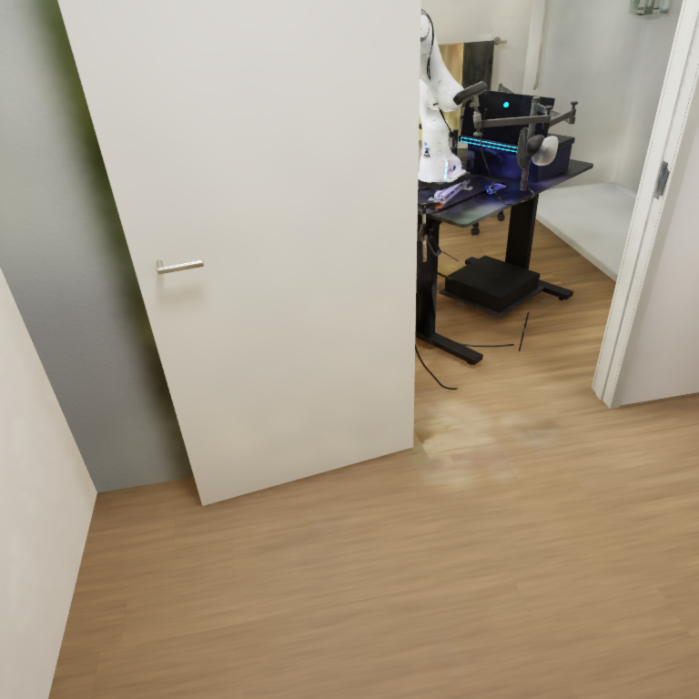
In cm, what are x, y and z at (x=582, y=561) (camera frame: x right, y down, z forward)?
(72.3, 65.8, 178.3)

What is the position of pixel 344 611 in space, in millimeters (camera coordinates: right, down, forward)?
(-15, 769, 1684)

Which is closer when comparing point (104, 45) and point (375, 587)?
point (104, 45)

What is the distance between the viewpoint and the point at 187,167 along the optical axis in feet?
4.646

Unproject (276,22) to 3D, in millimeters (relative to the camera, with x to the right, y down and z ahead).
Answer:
(-168, -750, 1314)

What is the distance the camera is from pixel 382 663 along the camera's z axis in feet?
5.100

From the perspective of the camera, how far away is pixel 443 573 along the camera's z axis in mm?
1770

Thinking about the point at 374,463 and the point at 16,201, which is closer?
the point at 16,201

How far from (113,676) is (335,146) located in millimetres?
1548

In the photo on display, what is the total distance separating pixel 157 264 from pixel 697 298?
1912 mm

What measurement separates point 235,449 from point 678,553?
145.1cm

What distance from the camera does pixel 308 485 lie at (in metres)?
2.097

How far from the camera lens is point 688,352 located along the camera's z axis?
2.282 metres

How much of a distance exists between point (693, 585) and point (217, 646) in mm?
1397

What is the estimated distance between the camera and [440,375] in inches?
102.71

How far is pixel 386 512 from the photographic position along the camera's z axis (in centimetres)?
197.6

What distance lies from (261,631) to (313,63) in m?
1.532

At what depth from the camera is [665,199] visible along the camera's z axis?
1867mm

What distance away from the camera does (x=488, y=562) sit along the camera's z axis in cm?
179.4

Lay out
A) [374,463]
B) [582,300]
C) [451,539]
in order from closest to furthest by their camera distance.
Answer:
[451,539] < [374,463] < [582,300]

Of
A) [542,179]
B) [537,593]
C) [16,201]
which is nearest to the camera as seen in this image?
[16,201]

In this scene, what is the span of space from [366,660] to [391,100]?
1498 millimetres

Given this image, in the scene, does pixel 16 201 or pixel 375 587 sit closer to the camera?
pixel 16 201
